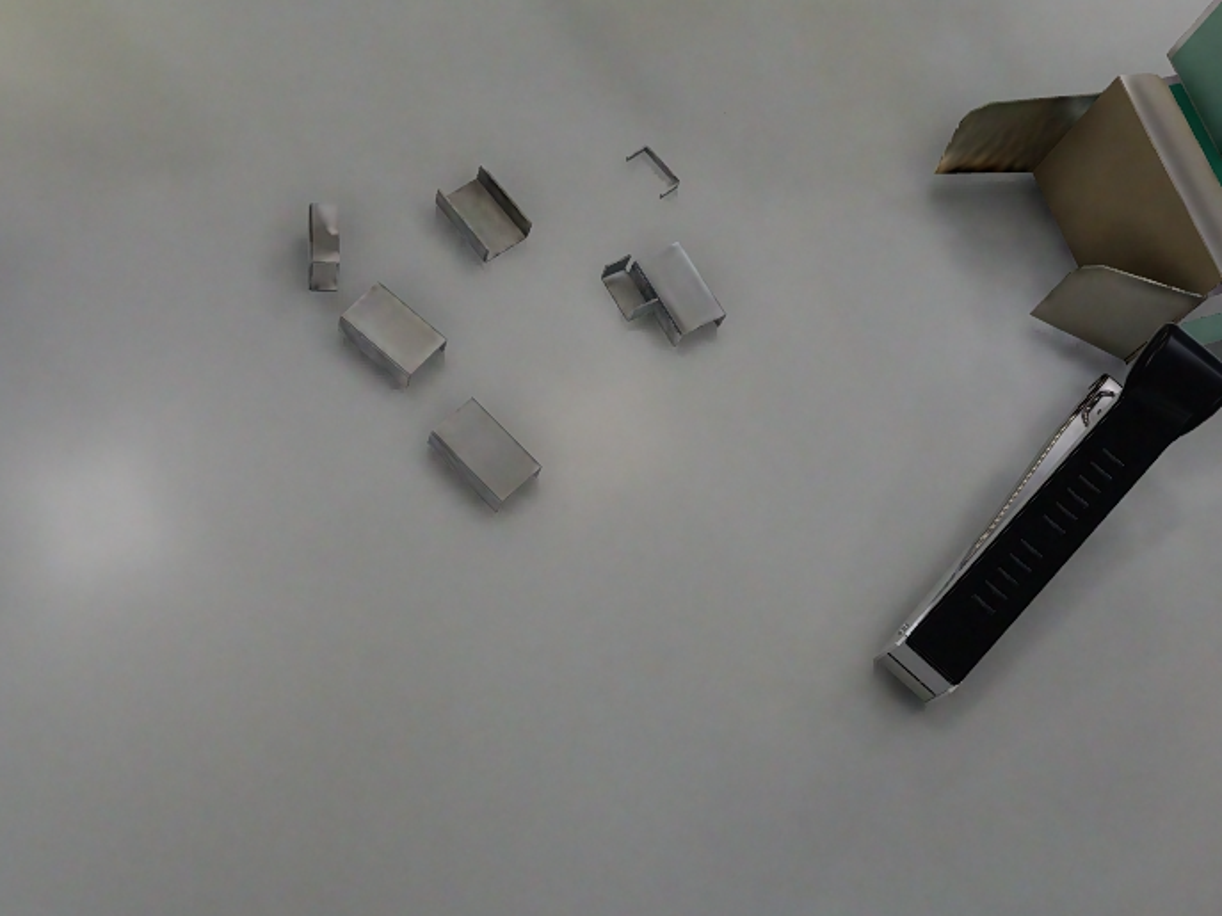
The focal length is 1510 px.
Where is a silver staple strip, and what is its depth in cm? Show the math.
Position in the image: (488, 216)
Edges: (462, 187), (511, 247)
Size in the image = √((511 − 462)² + (247 − 187)²) = 77 px
True size ≈ 1.8 cm
Depth = focal length × true size / size in the image = 1510 × 1.8 / 77 = 35.3 cm
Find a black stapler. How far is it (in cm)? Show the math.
Position in the image: (1032, 525)
Edges: (894, 674), (1203, 345)
Size in the image = √((1203 − 894)² + (674 − 345)²) = 451 px
True size ≈ 9.2 cm
Depth = focal length × true size / size in the image = 1510 × 9.2 / 451 = 30.8 cm
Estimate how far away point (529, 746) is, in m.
0.296
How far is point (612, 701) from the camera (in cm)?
30.2
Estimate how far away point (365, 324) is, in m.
0.315
